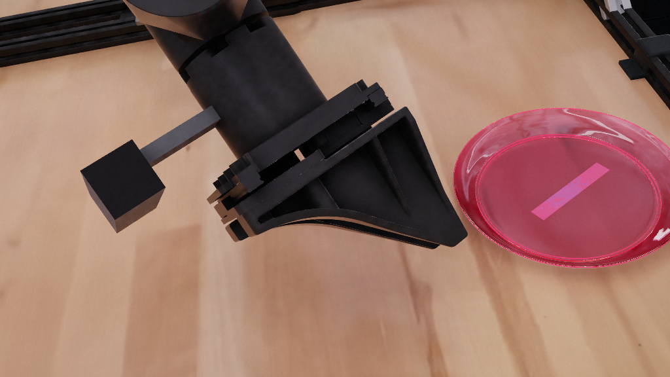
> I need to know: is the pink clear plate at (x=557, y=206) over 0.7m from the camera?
Nope.
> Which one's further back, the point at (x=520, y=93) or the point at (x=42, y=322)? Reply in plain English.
My answer is the point at (x=520, y=93).
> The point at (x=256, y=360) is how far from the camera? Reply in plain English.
Approximately 0.416m.
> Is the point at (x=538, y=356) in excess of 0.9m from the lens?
Nope.
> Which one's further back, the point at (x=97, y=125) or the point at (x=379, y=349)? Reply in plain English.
The point at (x=97, y=125) sits farther back.
